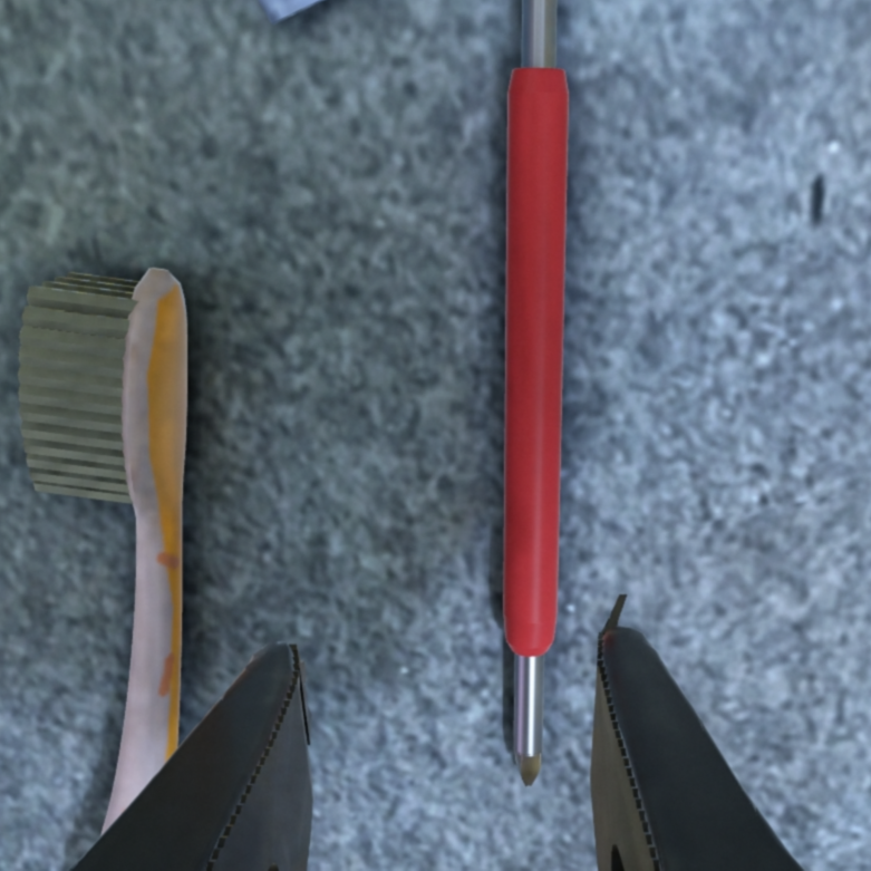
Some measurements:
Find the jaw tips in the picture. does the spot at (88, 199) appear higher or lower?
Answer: The spot at (88, 199) is higher in the picture.
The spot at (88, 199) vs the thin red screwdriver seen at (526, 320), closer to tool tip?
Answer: The hand is nearer to either the spot at (88, 199) or the thin red screwdriver seen at (526, 320), and that one is the thin red screwdriver seen at (526, 320).
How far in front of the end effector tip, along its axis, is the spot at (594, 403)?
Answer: The gripper's remaining advance to be level with the spot at (594, 403) is 3.5 centimeters.
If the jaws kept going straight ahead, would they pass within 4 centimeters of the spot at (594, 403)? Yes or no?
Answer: Yes
